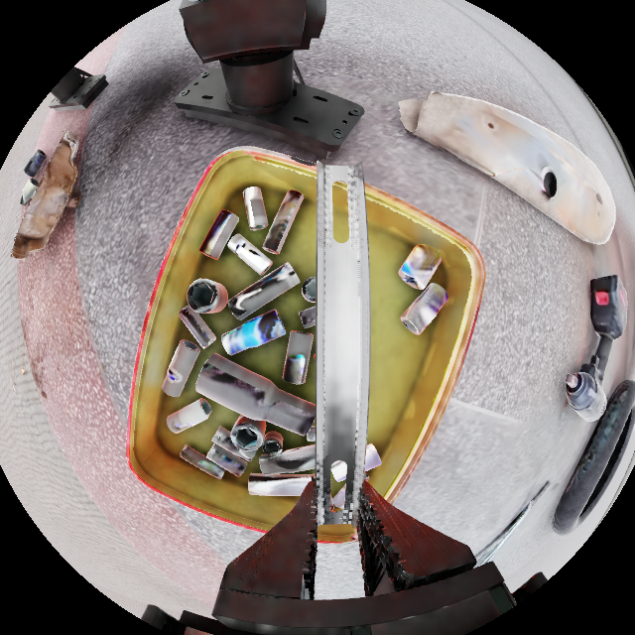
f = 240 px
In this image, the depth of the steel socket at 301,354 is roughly 17.8 centimeters.
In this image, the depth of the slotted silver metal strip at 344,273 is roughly 9.8 centimeters.
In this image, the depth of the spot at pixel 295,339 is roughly 17.8 centimeters.
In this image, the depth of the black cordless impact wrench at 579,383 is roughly 19.6 centimeters.
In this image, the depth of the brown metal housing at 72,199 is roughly 15.4 centimeters.
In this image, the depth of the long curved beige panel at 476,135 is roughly 17.5 centimeters.
